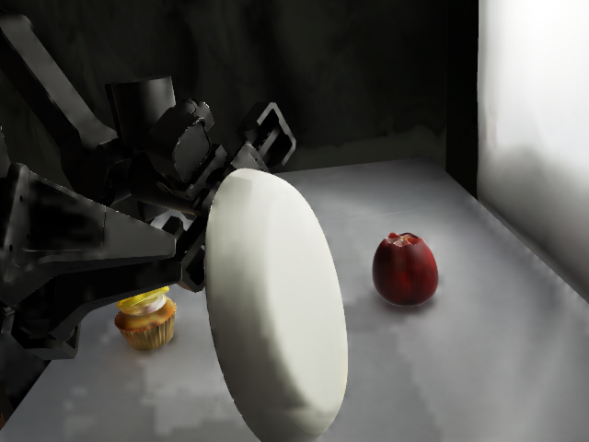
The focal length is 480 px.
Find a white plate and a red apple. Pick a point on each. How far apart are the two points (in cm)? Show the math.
White plate: at (303, 350), depth ≈ 28.8 cm
Red apple: at (411, 263), depth ≈ 52.0 cm
Difference in the image plane ≈ 12.7 cm
Depth difference = 52.0 − 28.8 = 23.2 cm
Straight-line distance = √(difference in the image plane² + depth difference²) = √(12.7² + 23.2²) = 26.4 cm
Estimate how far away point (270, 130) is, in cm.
46.9
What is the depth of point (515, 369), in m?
0.438
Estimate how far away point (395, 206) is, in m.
0.847
